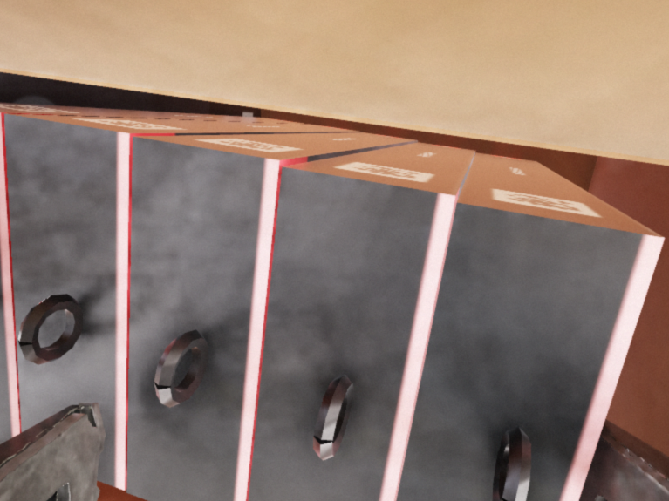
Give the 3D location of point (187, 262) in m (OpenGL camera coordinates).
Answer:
(-0.026, -0.002, -0.090)

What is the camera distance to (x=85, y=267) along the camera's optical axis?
9.7 centimetres

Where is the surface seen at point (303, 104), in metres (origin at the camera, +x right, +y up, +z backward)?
(-0.004, 0.020, -0.068)

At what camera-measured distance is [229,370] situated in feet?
0.303

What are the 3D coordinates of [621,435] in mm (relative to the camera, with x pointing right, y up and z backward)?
(48, -31, -85)

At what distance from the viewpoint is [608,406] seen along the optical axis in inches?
2.95

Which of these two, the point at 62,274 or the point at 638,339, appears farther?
the point at 638,339

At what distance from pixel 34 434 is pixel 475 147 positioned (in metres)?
0.214

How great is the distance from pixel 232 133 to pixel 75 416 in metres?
0.071

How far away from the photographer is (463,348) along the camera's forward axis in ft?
0.260

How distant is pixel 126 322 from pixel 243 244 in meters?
0.031

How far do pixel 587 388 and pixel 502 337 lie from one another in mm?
14

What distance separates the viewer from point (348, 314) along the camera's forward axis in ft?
0.273

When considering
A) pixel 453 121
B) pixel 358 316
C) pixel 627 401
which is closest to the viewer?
pixel 453 121

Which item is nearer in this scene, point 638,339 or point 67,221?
point 67,221

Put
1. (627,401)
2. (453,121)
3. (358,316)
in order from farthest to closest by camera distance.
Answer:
(627,401)
(358,316)
(453,121)

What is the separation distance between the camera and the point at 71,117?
0.347ft

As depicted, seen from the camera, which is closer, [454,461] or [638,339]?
[454,461]

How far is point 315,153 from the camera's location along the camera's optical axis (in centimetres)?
10.1

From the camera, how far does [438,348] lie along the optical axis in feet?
0.263

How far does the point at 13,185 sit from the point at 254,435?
6.7 centimetres

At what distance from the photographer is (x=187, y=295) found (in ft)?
0.300

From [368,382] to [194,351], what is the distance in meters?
0.032
